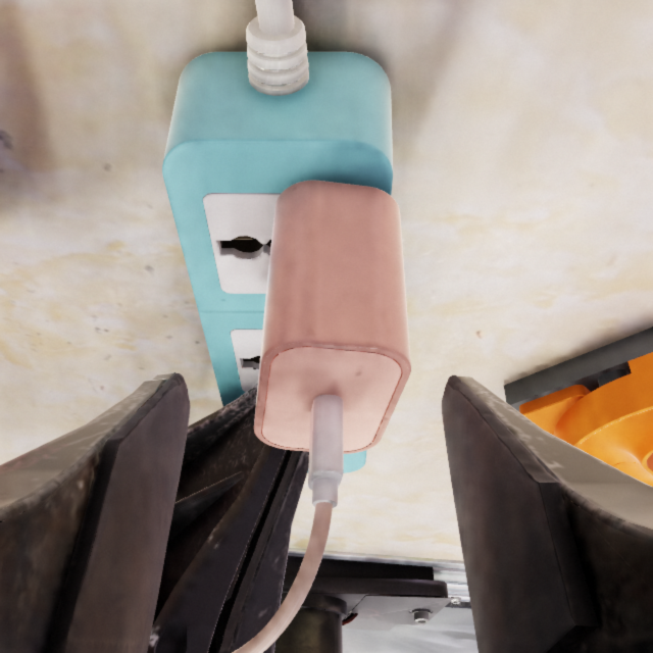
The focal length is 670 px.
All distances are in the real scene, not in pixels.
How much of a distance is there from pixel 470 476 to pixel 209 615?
8.7 cm

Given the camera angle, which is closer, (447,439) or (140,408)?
(140,408)

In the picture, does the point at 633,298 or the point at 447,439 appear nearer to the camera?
the point at 447,439

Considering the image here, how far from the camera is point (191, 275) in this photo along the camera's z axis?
16.7cm

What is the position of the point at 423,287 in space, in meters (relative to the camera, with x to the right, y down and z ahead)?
(0.032, -0.013, 0.218)

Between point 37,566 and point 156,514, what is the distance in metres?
0.047

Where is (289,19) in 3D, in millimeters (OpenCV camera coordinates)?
(-7, -61, 132)

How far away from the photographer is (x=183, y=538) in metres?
0.198

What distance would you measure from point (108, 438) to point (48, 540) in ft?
0.076

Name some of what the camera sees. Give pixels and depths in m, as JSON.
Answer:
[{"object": "pink plug", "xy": [313, 372], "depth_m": 0.123}, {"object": "thin pink charging cable", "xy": [302, 587], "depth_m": 0.116}]

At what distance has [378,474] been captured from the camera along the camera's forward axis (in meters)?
0.337

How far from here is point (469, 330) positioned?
0.777 ft

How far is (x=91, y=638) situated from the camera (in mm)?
93

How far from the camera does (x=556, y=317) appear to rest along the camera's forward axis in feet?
0.756

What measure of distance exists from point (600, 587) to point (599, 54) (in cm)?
12.2

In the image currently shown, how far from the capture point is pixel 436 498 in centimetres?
36.1

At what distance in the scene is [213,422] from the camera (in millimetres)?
204

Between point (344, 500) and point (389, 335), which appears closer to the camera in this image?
point (389, 335)
